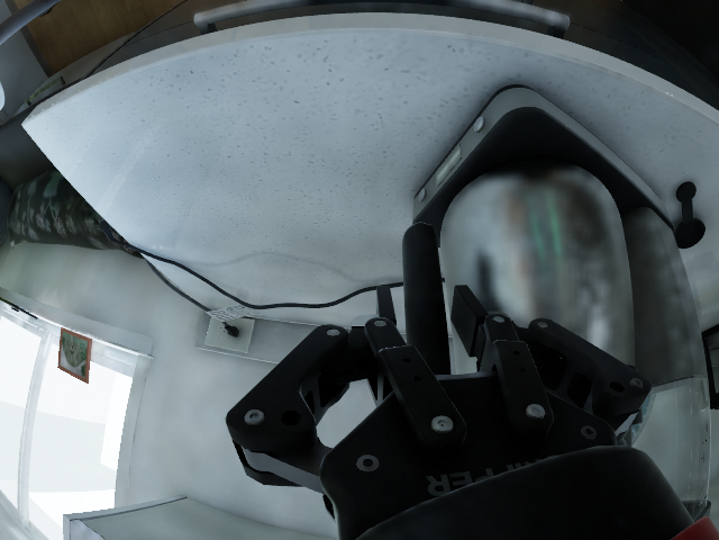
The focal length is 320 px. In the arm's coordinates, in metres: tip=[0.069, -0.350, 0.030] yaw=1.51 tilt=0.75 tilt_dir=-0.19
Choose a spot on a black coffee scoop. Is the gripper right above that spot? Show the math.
Black coffee scoop: at (689, 239)
Going straight down, the gripper lands at: (423, 224)
Offset right in the image ≈ 0.379 m
Offset up in the image ≈ -0.050 m
Image right, in the arm's axes = (cos(yaw), sin(yaw)) = (cos(1.51), sin(1.51)) = (0.061, 0.998)
Image up, in the arm's axes = (-sin(yaw), cos(yaw)) = (-0.998, 0.061)
Move = offset right × image right + offset up × image up = 0.379 × (0.061, 0.998) + (-0.050) × (-0.998, 0.061) = (0.073, 0.375) m
Goal = tip + move = (0.069, -0.350) + (0.073, 0.375) = (0.142, 0.025) m
Length of the move = √(0.073² + 0.375²) = 0.382 m
Lined up (within 0.02 m)? 0.382 ≥ 0.02, so no
